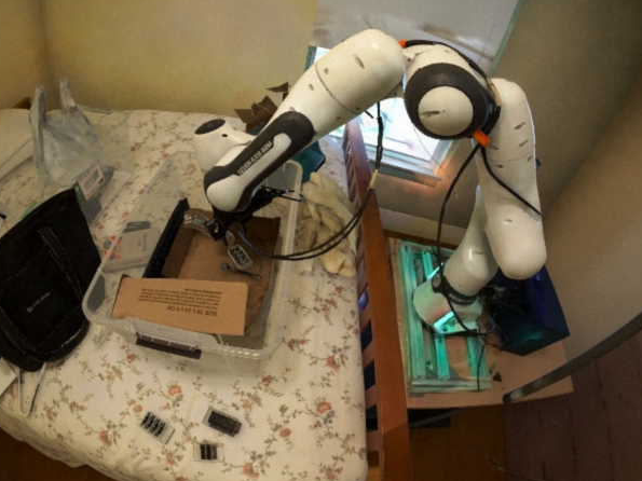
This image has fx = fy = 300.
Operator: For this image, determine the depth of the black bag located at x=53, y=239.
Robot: 50.0 cm
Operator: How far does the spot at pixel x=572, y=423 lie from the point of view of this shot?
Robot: 89.0 cm
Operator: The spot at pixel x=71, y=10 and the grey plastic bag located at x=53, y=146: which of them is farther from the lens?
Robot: the spot at pixel x=71, y=10
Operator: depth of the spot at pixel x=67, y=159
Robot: 76.0 cm
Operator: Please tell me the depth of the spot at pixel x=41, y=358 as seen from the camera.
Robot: 46.2 cm
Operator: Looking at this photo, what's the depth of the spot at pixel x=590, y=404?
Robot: 82.3 cm
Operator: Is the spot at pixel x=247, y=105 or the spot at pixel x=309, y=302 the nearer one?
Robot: the spot at pixel x=309, y=302
